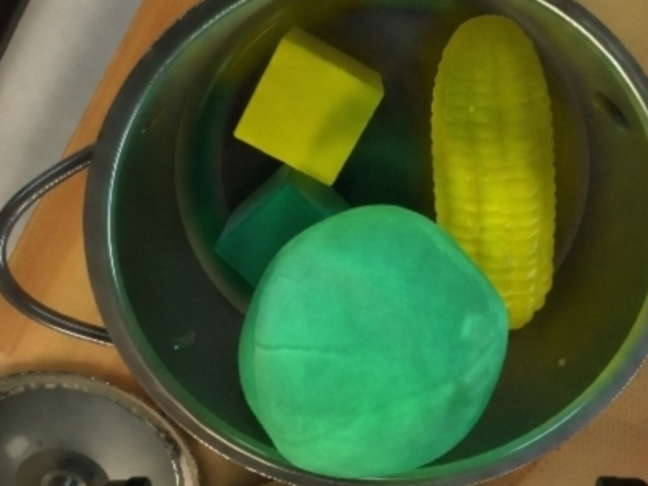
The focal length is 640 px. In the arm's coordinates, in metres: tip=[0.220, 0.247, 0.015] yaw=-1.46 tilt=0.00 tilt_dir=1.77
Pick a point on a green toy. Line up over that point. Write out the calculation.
Green toy: at (359, 332)
Where the gripper would land: (372, 391)
Offset right in the picture ≈ -0.003 m
Offset up in the picture ≈ 0.010 m
Picture right, in the arm's axes = (cos(yaw), sin(yaw)) = (cos(-1.46), sin(-1.46)) = (0.111, -0.994)
Picture up, in the arm's axes = (-sin(yaw), cos(yaw)) = (0.994, 0.111)
Move = offset right · picture right + offset up · picture up = -0.003 · (0.111, -0.994) + 0.010 · (0.994, 0.111) = (0.010, 0.004) m
Target = tip + move = (0.220, 0.247) + (0.010, 0.004) = (0.230, 0.251) m
Length of the move = √(0.010² + 0.004²) = 0.011 m
Lined up before moving (within 0.02 m)? 0.011 < 0.02, so yes
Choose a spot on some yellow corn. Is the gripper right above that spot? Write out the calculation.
Yellow corn: at (478, 99)
Where the gripper would land: (372, 391)
Offset right in the picture ≈ 0.027 m
Offset up in the picture ≈ 0.052 m
Picture right, in the arm's axes = (cos(yaw), sin(yaw)) = (cos(-1.46), sin(-1.46)) = (0.111, -0.994)
Picture up, in the arm's axes = (-sin(yaw), cos(yaw)) = (0.994, 0.111)
Move = offset right · picture right + offset up · picture up = 0.027 · (0.111, -0.994) + 0.052 · (0.994, 0.111) = (0.055, -0.021) m
Target = tip + move = (0.220, 0.247) + (0.055, -0.021) = (0.275, 0.226) m
Length of the move = √(0.055² + (-0.021)²) = 0.059 m
Lined up (within 0.02 m)? 0.059 ≥ 0.02, so no
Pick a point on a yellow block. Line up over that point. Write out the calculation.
Yellow block: at (324, 118)
Where the gripper would land: (372, 391)
Offset right in the picture ≈ -0.012 m
Offset up in the picture ≈ 0.047 m
Picture right, in the arm's axes = (cos(yaw), sin(yaw)) = (cos(-1.46), sin(-1.46)) = (0.111, -0.994)
Picture up, in the arm's axes = (-sin(yaw), cos(yaw)) = (0.994, 0.111)
Move = offset right · picture right + offset up · picture up = -0.012 · (0.111, -0.994) + 0.047 · (0.994, 0.111) = (0.045, 0.017) m
Target = tip + move = (0.220, 0.247) + (0.045, 0.017) = (0.265, 0.264) m
Length of the move = √(0.045² + 0.017²) = 0.048 m
Lined up before moving (within 0.02 m)? 0.048 ≥ 0.02, so no
